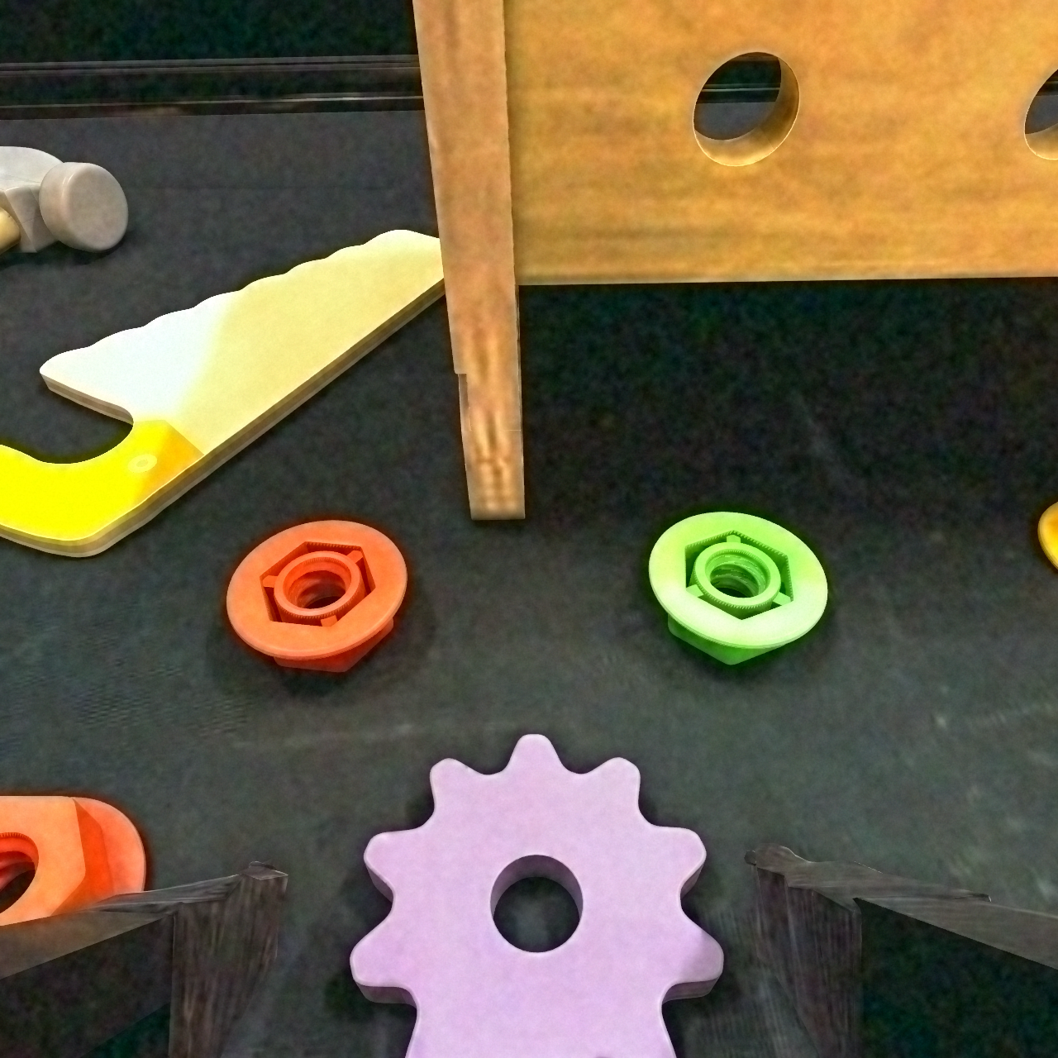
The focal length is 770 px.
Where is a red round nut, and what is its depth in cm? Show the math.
Pixel: (361, 621)
Edge pixels: (229, 584), (401, 603)
Apparent size = sqrt((401 - 229)**2 + (603 - 584)**2) = 173 px
Real size ~ 3.4 cm
Distance = focal length * real size / apparent size = 770 * 3.4 / 173 = 15.1 cm
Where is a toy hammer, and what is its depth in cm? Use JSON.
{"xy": [70, 203], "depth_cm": 25.0}
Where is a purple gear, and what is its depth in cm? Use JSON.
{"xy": [459, 1016], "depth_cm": 10.2}
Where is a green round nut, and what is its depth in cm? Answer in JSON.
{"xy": [776, 605], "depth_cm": 14.7}
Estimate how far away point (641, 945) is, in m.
0.107
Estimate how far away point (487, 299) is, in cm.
13.7
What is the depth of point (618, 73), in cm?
11.6
